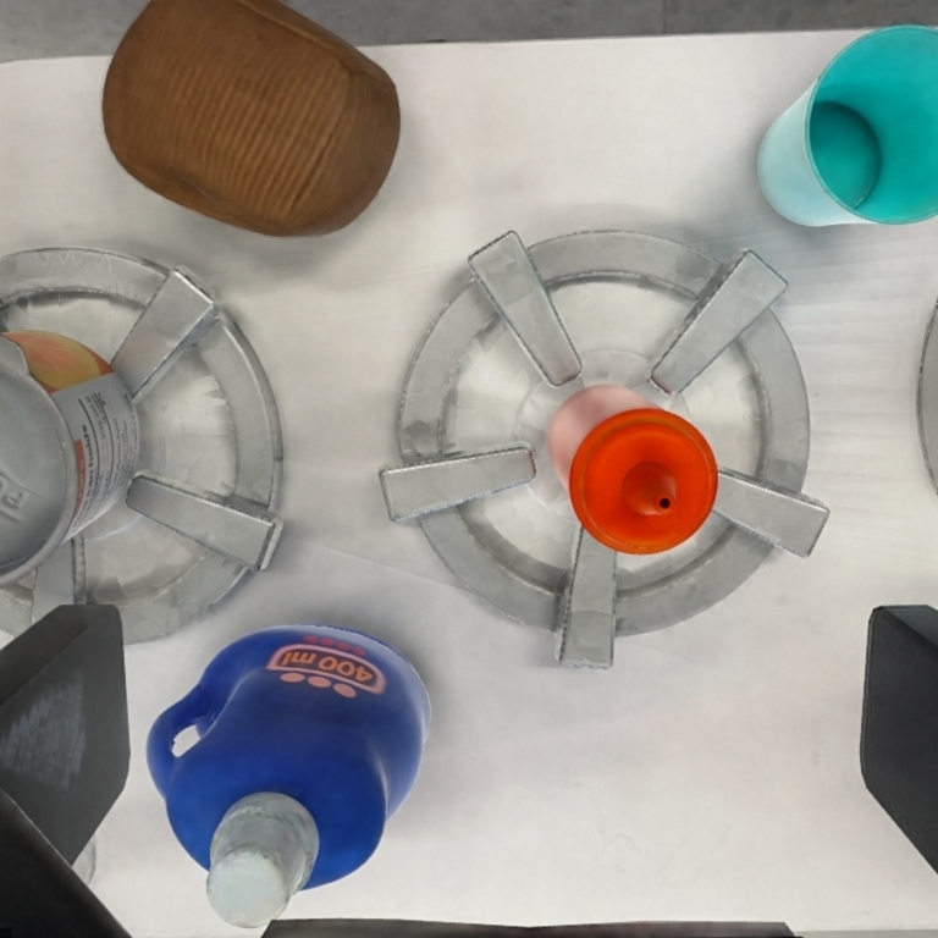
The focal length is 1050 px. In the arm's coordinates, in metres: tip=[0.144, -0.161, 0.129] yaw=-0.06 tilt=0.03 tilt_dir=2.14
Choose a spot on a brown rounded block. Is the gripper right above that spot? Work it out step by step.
Brown rounded block: pixel (253, 123)
Going straight down, the gripper lands at: (487, 452)
Gap right in the image ≈ -0.058 m
Gap up in the image ≈ 0.089 m
Image right, in the arm's axes = (cos(yaw), sin(yaw)) = (cos(-0.06), sin(-0.06)) = (0.998, -0.060)
Image up, in the arm's axes = (-sin(yaw), cos(yaw)) = (0.060, 0.998)
Move = gap right × image right + gap up × image up = -0.058 × (0.998, -0.060) + 0.089 × (0.060, 0.998) = (-0.053, 0.092) m
Goal = tip + move = (0.144, -0.161) + (-0.053, 0.092) = (0.091, -0.069) m
Length of the move = √((-0.053)² + 0.092²) = 0.106 m
Lined up (within 0.02 m)? 0.106 ≥ 0.02, so no
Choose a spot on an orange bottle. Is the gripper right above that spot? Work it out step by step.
Orange bottle: pixel (635, 465)
Going straight down, the gripper lands at: (487, 452)
Gap right in the image ≈ 0.034 m
Gap up in the image ≈ 0.009 m
Image right, in the arm's axes = (cos(yaw), sin(yaw)) = (cos(-0.06), sin(-0.06)) = (0.998, -0.060)
Image up, in the arm's axes = (-sin(yaw), cos(yaw)) = (0.060, 0.998)
Move = gap right × image right + gap up × image up = 0.034 × (0.998, -0.060) + 0.009 × (0.060, 0.998) = (0.034, 0.007) m
Goal = tip + move = (0.144, -0.161) + (0.034, 0.007) = (0.178, -0.154) m
Length of the move = √(0.034² + 0.007²) = 0.035 m
Lined up (within 0.02 m)? 0.035 ≥ 0.02, so no
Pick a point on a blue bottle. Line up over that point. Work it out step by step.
Blue bottle: pixel (248, 716)
Going straight down, the gripper lands at: (487, 452)
Gap right in the image ≈ -0.062 m
Gap up in the image ≈ -0.062 m
Image right, in the arm's axes = (cos(yaw), sin(yaw)) = (cos(-0.06), sin(-0.06)) = (0.998, -0.060)
Image up, in the arm's axes = (-sin(yaw), cos(yaw)) = (0.060, 0.998)
Move = gap right × image right + gap up × image up = -0.062 × (0.998, -0.060) + (-0.062) × (0.060, 0.998) = (-0.066, -0.058) m
Goal = tip + move = (0.144, -0.161) + (-0.066, -0.058) = (0.078, -0.219) m
Length of the move = √((-0.066)² + (-0.058)²) = 0.088 m
Lined up already (within 0.02 m)? 0.088 ≥ 0.02, so no
